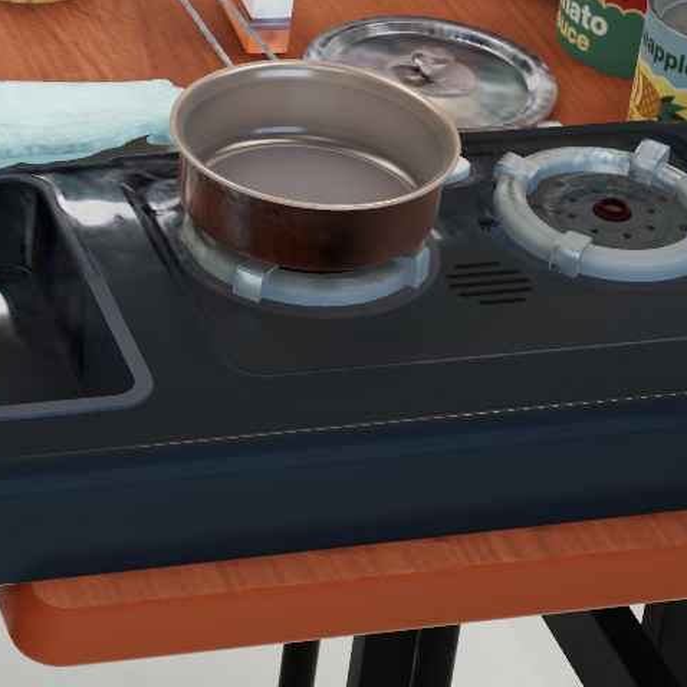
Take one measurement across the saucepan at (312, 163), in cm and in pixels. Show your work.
True size: about 9.6 cm
Edges: (180, 94), (432, 226)
Apparent size = sqrt((432 - 180)^2 + (226 - 94)^2) = 284 px
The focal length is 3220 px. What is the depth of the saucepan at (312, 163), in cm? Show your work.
Depth = focal length * true size / apparent size = 3220 * 9.6 / 284 = 108.8 cm
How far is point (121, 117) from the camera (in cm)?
115.4
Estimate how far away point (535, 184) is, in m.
1.127
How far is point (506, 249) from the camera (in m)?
1.093
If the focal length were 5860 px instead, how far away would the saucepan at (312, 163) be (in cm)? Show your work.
Depth = focal length * true size / apparent size = 5860 * 9.6 / 284 = 198.1 cm
